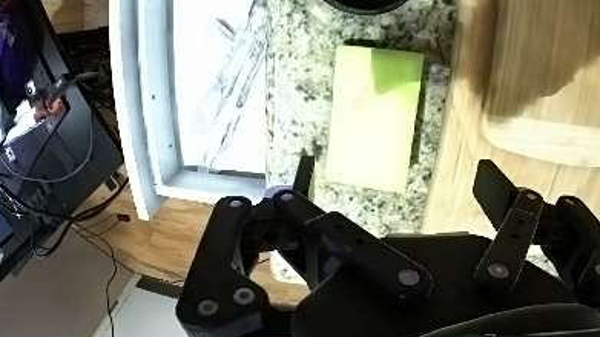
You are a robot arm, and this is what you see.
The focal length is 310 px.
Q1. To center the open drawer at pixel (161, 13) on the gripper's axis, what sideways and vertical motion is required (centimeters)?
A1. left 26.7, up 10.1

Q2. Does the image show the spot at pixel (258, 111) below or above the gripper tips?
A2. above

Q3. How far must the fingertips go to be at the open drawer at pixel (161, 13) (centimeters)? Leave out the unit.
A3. 36.1

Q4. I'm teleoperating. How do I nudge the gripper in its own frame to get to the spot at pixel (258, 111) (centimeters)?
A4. left 14.0, down 3.9, forward 22.9

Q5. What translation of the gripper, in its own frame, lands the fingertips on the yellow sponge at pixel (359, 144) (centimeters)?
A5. left 1.6, down 2.1, forward 7.7

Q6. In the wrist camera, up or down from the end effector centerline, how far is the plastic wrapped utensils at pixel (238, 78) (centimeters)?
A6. up 0.7

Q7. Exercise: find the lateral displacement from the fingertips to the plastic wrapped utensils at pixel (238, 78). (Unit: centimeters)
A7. left 15.9

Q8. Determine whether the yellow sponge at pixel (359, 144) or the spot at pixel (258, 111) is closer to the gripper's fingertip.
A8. yellow sponge at pixel (359, 144)

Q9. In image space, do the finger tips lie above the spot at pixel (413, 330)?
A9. yes

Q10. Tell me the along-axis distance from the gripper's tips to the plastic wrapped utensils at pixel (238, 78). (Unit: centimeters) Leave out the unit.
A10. 21.3

